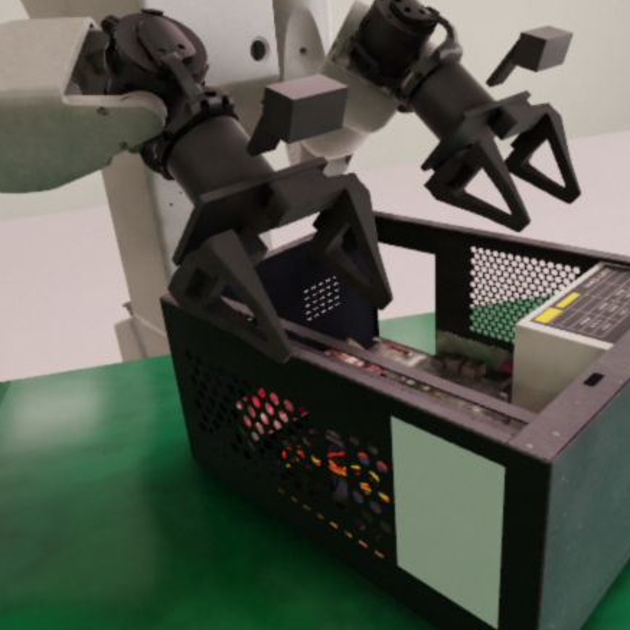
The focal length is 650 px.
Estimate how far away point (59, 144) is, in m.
0.449
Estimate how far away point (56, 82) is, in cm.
41.9
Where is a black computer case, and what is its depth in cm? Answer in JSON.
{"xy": [503, 508], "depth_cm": 34.5}
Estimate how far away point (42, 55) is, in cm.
43.8
